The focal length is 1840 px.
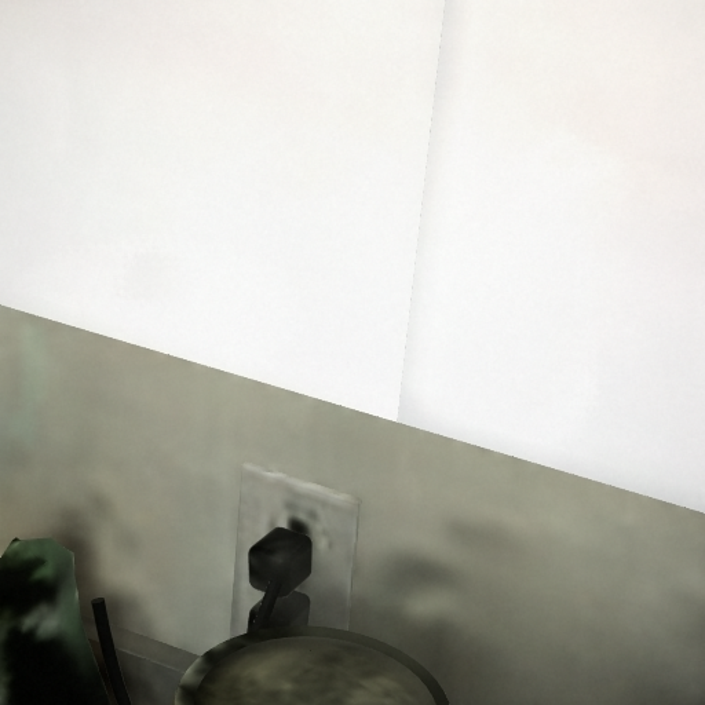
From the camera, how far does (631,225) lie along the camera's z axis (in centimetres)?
45.9

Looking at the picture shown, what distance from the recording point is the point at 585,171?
0.459m

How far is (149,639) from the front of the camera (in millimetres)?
1061

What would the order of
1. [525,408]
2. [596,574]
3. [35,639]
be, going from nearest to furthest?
1. [525,408]
2. [596,574]
3. [35,639]

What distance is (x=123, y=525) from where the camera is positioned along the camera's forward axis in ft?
3.405

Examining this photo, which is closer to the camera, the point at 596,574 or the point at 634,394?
the point at 634,394

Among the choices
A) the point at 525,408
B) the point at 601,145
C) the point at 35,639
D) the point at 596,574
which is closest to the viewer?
the point at 601,145

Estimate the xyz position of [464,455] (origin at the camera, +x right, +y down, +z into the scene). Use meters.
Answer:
(0.056, 0.051, 0.924)

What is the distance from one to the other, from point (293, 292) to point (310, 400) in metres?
0.443

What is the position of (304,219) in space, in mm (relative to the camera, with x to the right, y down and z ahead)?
(-13, -36, 498)

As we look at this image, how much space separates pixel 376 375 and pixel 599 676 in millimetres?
478

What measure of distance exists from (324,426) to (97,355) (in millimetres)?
136

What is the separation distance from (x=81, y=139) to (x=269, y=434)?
464 mm

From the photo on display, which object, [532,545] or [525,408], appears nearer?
[525,408]

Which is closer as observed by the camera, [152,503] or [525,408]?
[525,408]

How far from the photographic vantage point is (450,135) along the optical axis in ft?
1.543

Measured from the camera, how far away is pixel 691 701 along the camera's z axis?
925 mm

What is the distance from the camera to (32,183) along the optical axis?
20.95 inches

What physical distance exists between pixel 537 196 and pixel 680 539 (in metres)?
0.458

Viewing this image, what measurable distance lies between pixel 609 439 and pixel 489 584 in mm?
473

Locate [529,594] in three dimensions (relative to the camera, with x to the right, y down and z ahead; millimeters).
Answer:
(90, 124, 941)

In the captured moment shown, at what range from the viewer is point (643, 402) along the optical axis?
47.7 cm

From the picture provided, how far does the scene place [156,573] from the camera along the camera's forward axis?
104.2cm
